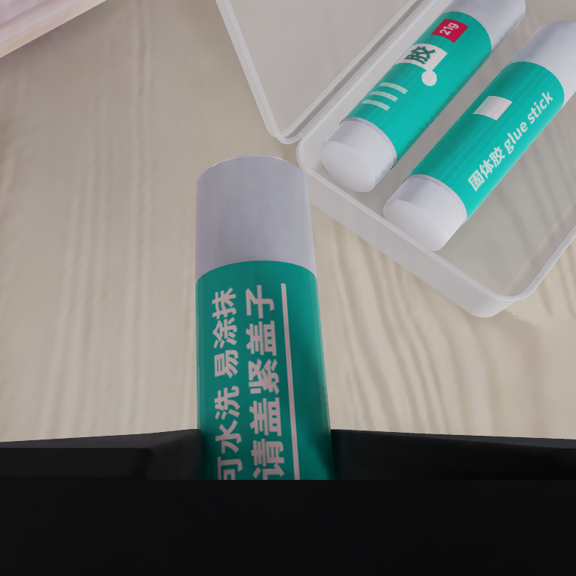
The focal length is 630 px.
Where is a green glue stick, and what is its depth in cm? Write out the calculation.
Pixel: (234, 227)
Endpoints: (195, 324), (320, 315)
Span in the image = sqrt((320 - 195)^2 + (324 - 315)^2) = 125 px
Physical span: about 2.4 cm
Distance = focal length * physical span / span in the image = 630 * 2.4 / 125 = 12.1 cm
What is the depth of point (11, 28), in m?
0.249
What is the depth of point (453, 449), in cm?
6.3
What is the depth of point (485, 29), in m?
0.227
